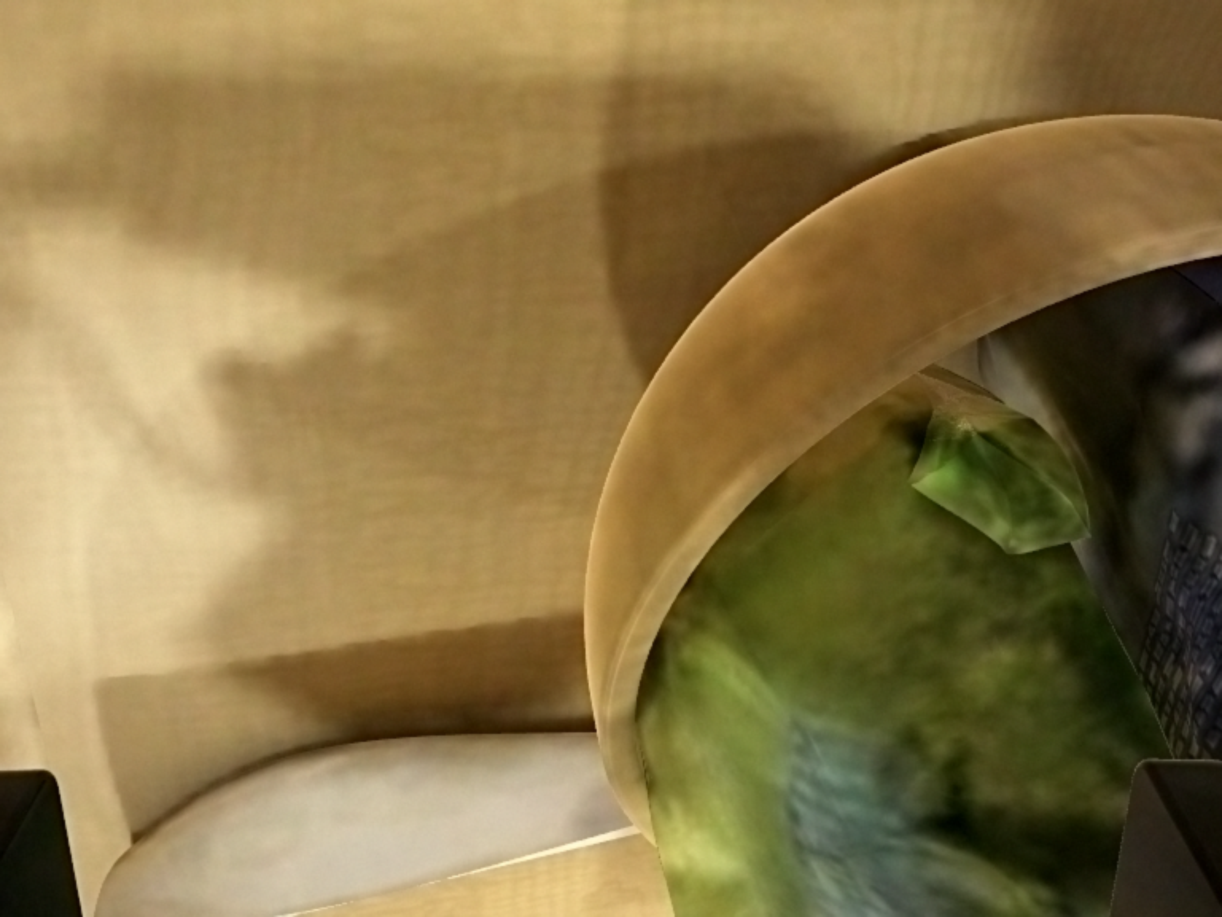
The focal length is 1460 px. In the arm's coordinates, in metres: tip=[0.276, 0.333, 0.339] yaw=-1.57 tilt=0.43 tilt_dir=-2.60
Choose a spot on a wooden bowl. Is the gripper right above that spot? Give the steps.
Wooden bowl: at (1122, 212)
Going straight down, the gripper lands: above the image
Offset right in the image ≈ 0.150 m
Offset up in the image ≈ -0.070 m
Image right, in the arm's axes = (cos(yaw), sin(yaw)) = (cos(-1.57), sin(-1.57)) = (0.001, -1.000)
Image up, in the arm's axes = (-sin(yaw), cos(yaw)) = (1.000, 0.001)
Move = offset right · image right + offset up · image up = 0.150 · (0.001, -1.000) + (-0.070) · (1.000, 0.001) = (-0.070, -0.150) m
New position = tip + move = (0.276, 0.333) + (-0.070, -0.150) = (0.206, 0.183) m
Distance to move = √((-0.070)² + (-0.150)²) = 0.166 m
Lined up (within 0.02 m)? 0.166 ≥ 0.02, so no
